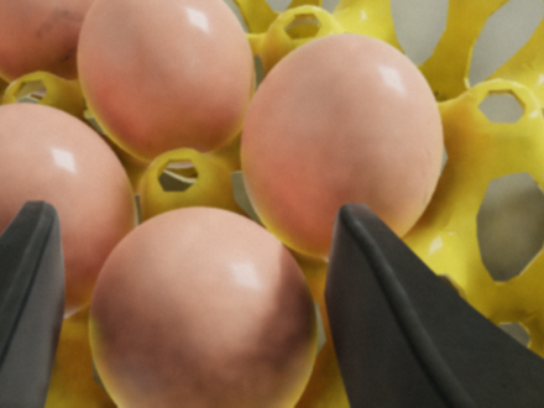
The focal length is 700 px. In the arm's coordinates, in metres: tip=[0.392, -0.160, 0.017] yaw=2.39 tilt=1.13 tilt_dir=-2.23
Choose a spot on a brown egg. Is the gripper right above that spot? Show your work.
Brown egg: at (341, 87)
Where the gripper would land: (227, 321)
Offset right in the picture ≈ 0.029 m
Offset up in the picture ≈ 0.023 m
Picture right, in the arm's axes = (cos(yaw), sin(yaw)) = (cos(2.39), sin(2.39)) = (-0.731, 0.683)
Picture up, in the arm's axes = (-sin(yaw), cos(yaw)) = (-0.683, -0.731)
Move = offset right × picture right + offset up × picture up = 0.029 × (-0.731, 0.683) + 0.023 × (-0.683, -0.731) = (-0.037, 0.003) m
Goal = tip + move = (0.392, -0.160) + (-0.037, 0.003) = (0.355, -0.157) m
Length of the move = √((-0.037)² + 0.003²) = 0.037 m
Lined up (within 0.02 m)? 0.037 ≥ 0.02, so no
